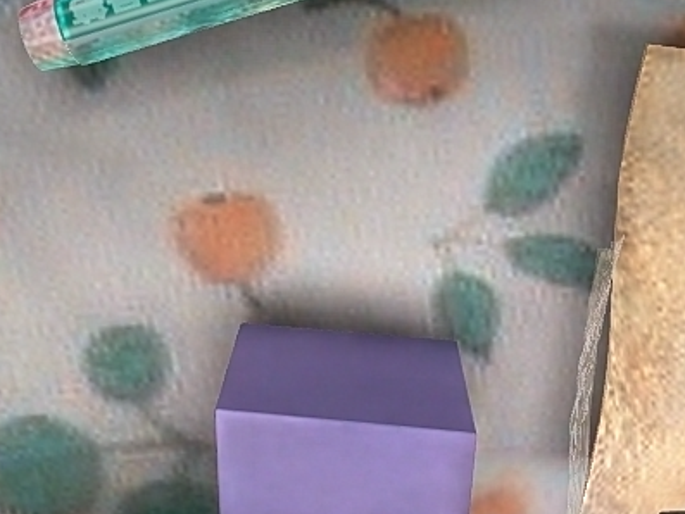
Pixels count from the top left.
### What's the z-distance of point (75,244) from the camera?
27.2 cm.

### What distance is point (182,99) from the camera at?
26.0 cm.

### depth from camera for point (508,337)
27.7 cm.

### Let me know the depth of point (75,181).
26.7 cm.

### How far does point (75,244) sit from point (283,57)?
6.7 cm.

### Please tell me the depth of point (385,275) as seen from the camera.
27.2 cm.

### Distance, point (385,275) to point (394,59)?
5.1 cm.

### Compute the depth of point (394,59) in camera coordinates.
25.8 cm.

